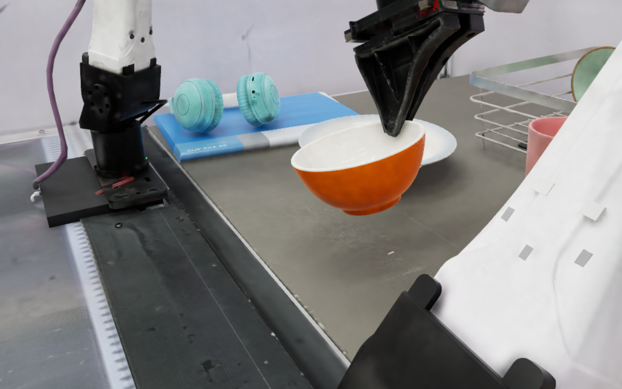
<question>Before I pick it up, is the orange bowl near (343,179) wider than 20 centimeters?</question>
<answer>No.</answer>
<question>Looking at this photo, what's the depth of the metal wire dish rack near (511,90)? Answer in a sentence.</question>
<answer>The depth is 72.4 centimeters.</answer>
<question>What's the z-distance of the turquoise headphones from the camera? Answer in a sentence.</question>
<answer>The camera is 86.6 centimeters from the turquoise headphones.</answer>
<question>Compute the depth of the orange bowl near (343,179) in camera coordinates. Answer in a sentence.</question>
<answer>It's 44.4 centimeters away.</answer>
